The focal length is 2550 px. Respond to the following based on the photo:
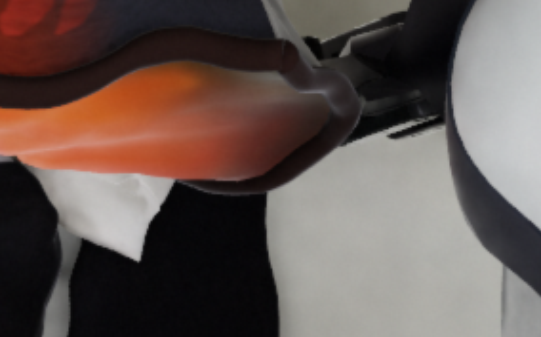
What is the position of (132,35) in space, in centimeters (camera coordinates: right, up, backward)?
(-3.2, 3.1, -58.8)

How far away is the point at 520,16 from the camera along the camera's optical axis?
22.95 inches

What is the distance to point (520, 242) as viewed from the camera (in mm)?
582

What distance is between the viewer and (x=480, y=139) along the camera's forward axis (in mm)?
588

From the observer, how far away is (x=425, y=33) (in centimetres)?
77.1

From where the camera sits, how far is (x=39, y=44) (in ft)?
1.90

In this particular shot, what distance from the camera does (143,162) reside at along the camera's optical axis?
67.9cm

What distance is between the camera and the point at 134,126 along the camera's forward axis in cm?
63.0

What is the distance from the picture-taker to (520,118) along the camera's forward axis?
57.6 cm

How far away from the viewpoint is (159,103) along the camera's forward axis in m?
0.62
